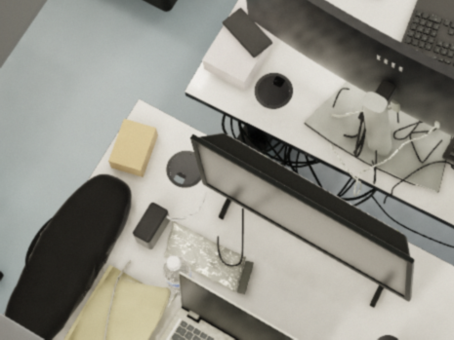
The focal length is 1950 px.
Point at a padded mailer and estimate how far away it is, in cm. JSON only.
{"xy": [144, 315], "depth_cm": 436.1}
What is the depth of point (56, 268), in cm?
439.5
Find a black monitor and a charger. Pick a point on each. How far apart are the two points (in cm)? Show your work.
Black monitor: at (381, 252), depth ≈ 416.8 cm
Charger: at (158, 222), depth ≈ 444.9 cm
Offset across the image ≈ 50.0 cm
Depth offset = 444.9 - 416.8 = 28.1 cm
Distance = sqrt(offset across the image^2 + depth offset^2) = sqrt(50.0^2 + 28.1^2) = 57.4 cm
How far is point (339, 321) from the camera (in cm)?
443.7
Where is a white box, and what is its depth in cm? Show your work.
Position in the image: (242, 66)
Opposite edges: (215, 37), (261, 65)
Size in pixels = sqrt((261 - 215)^2 + (65 - 37)^2) = 54 px
True size ≈ 12.7 cm
Depth = focal length * true size / size in pixels = 1950 * 12.7 / 54 = 458.6 cm
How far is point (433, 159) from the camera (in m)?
4.550
